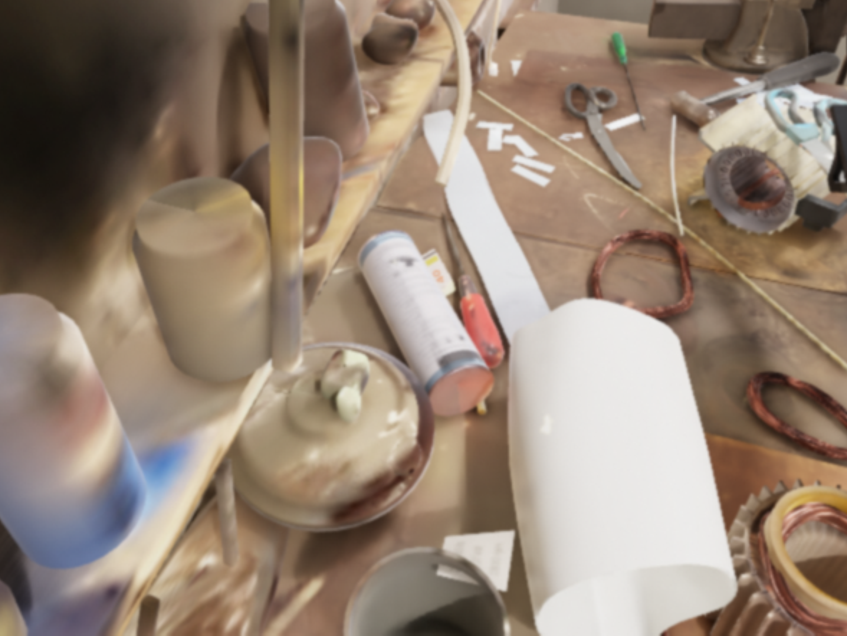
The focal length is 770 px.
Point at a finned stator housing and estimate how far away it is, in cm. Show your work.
Position in the image: (732, 193)
Edges: (703, 128), (790, 225)
Span in the image = √((790 - 703)² + (225 - 128)²) = 130 px
Actual span ≈ 14.4 cm
Depth = focal length · actual span / span in the image = 770 · 14.4 / 130 = 85.3 cm
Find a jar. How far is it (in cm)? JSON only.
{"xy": [187, 285], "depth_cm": 43.4}
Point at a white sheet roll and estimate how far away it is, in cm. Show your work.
Position in the image: (613, 396)
Edges: (511, 487), (707, 450)
Span in the image = √((707 - 511)² + (487 - 450)²) = 199 px
Actual span ≈ 14.4 cm
Depth = focal length · actual span / span in the image = 770 · 14.4 / 199 = 55.7 cm
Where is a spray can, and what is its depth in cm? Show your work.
Position in the image: (409, 289)
Edges: (377, 233), (471, 408)
Span in the image = √((471 - 377)² + (408 - 233)²) = 199 px
Actual span ≈ 21.4 cm
Depth = focal length · actual span / span in the image = 770 · 21.4 / 199 = 82.8 cm
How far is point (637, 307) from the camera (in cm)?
83.0
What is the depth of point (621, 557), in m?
0.48
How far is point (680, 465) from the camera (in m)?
0.54
